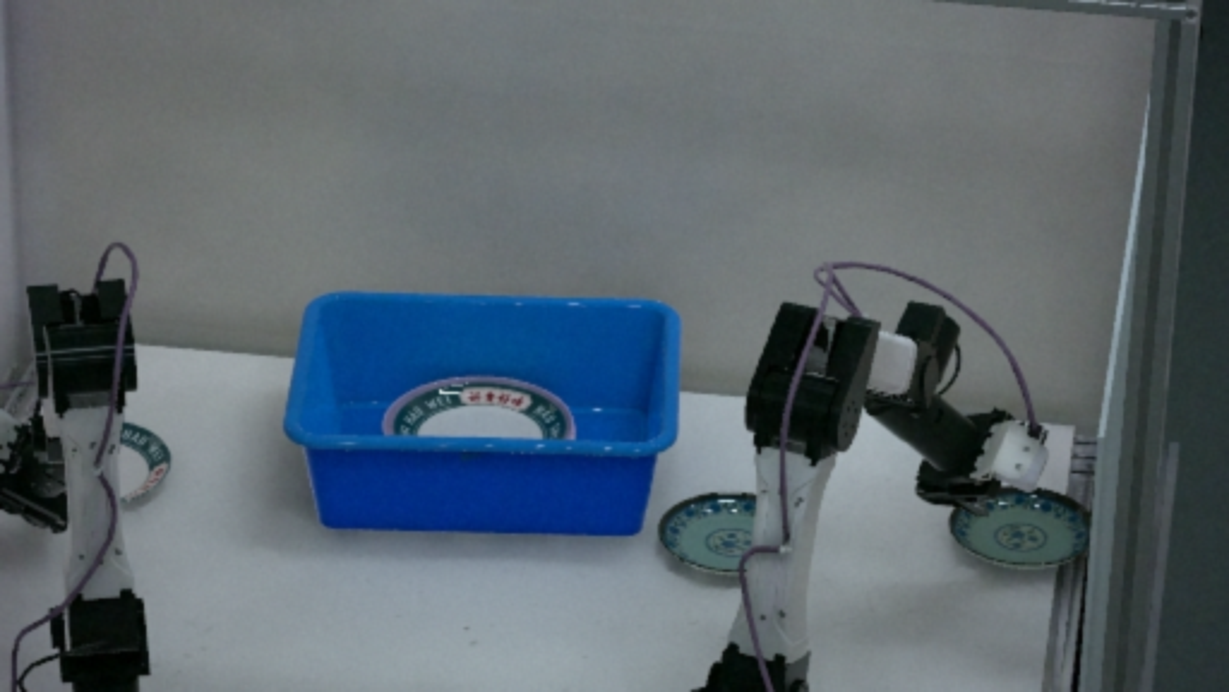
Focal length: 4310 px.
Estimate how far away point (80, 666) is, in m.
3.996
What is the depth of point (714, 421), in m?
4.588
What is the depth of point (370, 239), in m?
4.646
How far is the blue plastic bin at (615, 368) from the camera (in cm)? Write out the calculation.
Real size ≈ 39.6 cm
Edge pixels: (285, 408), (678, 419)
Apparent size = √((678 - 285)² + (419 - 408)²) = 393 px
Depth = focal length · real size / apparent size = 4310 · 39.6 / 393 = 434.3 cm
